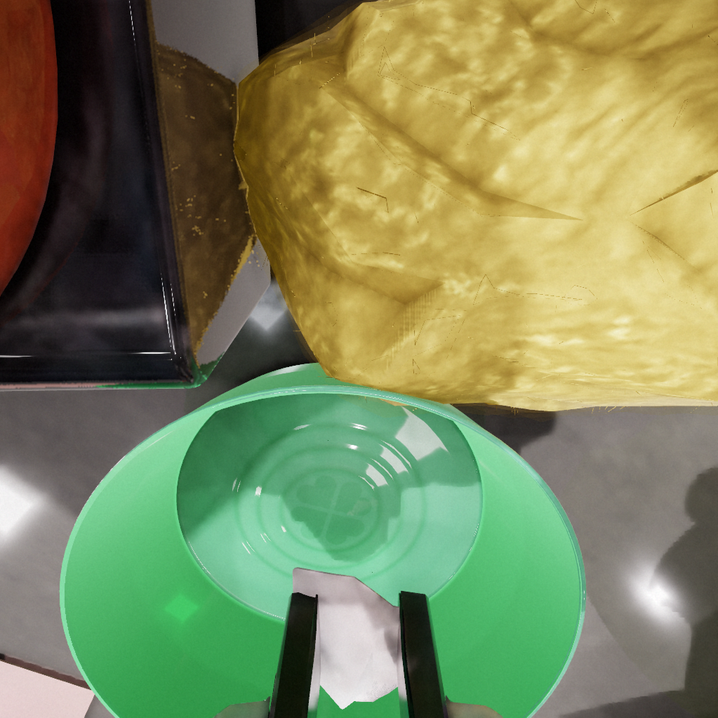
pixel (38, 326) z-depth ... 7.0 cm
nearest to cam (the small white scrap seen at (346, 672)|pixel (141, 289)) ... pixel (141, 289)
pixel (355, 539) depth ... 16.8 cm
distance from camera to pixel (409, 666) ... 10.6 cm
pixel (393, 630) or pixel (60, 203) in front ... pixel (60, 203)
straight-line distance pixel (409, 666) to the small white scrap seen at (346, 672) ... 2.9 cm
